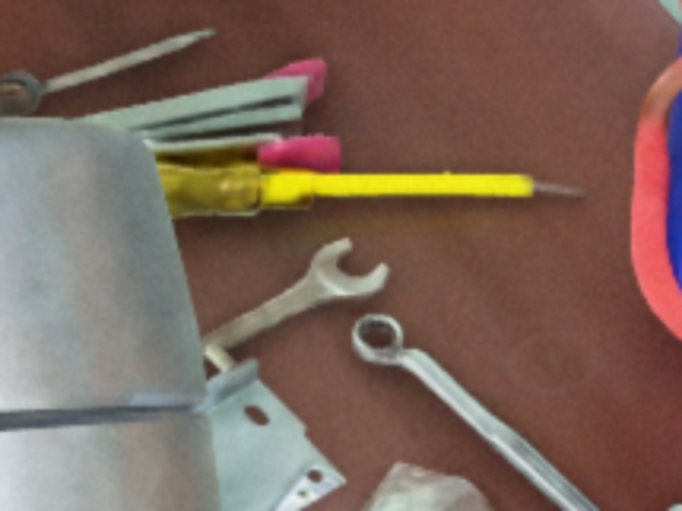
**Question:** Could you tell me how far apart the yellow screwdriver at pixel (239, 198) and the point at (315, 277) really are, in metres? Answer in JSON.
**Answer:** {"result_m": 0.04}

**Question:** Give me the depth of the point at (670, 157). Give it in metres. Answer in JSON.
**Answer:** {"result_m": 1.61}

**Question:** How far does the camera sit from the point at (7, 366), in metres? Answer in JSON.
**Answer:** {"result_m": 0.74}

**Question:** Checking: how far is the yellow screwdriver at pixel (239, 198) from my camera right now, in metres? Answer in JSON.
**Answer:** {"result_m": 1.67}

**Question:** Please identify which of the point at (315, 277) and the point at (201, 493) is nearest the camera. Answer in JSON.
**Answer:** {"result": "point at (201, 493)"}

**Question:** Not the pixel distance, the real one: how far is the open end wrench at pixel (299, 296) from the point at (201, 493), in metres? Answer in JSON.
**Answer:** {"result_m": 0.89}

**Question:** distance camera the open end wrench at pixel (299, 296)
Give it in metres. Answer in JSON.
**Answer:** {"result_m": 1.65}

